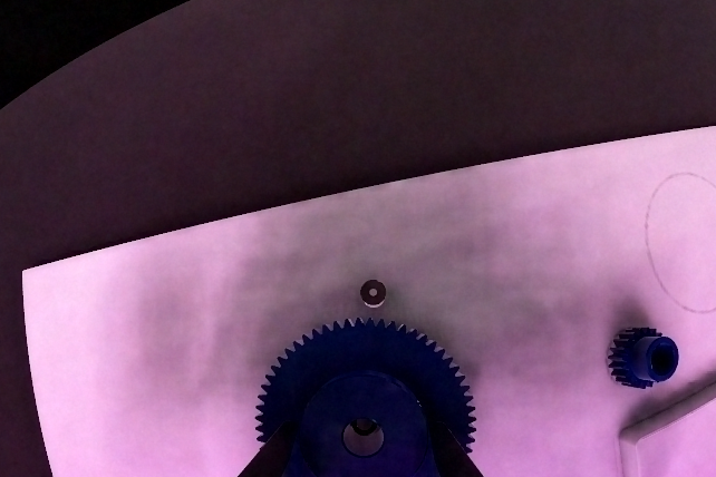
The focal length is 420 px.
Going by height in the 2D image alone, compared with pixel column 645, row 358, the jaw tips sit lower.
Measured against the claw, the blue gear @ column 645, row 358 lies right.
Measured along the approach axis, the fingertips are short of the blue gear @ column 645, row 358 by 1.7 centimeters.
